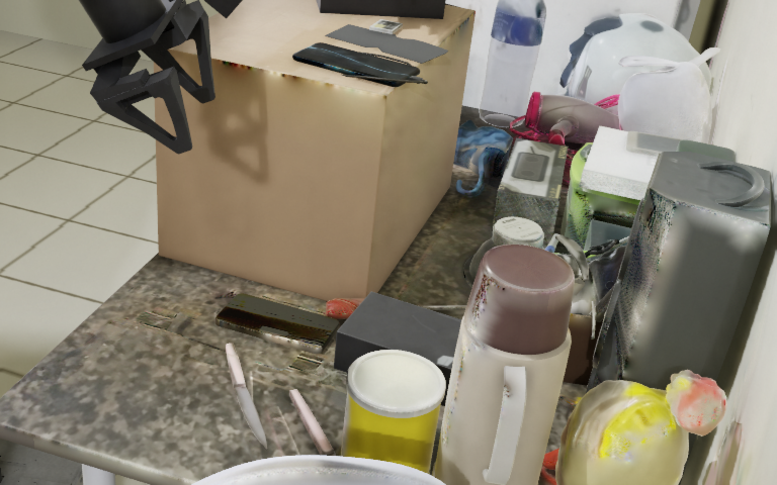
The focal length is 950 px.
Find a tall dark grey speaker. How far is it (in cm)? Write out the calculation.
Location: (690, 314)
Opposite edges: (621, 264), (745, 302)
Span in the image = sqrt((745 - 621)^2 + (302 - 264)^2) = 130 px
True span: about 12.2 cm
Distance = focal length * true span / span in the image = 950 * 12.2 / 130 = 89.2 cm
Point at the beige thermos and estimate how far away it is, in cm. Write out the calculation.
Location: (507, 439)
Opposite edges: (447, 395), (554, 415)
Span in the image = sqrt((554 - 447)^2 + (415 - 395)^2) = 109 px
True span: about 10.1 cm
Distance = focal length * true span / span in the image = 950 * 10.1 / 109 = 88.0 cm
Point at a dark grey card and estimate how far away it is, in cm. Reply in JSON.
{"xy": [418, 52], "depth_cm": 124.1}
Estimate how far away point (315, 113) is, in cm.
114.0
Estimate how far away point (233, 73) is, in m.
1.15
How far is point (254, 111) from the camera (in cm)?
116.6
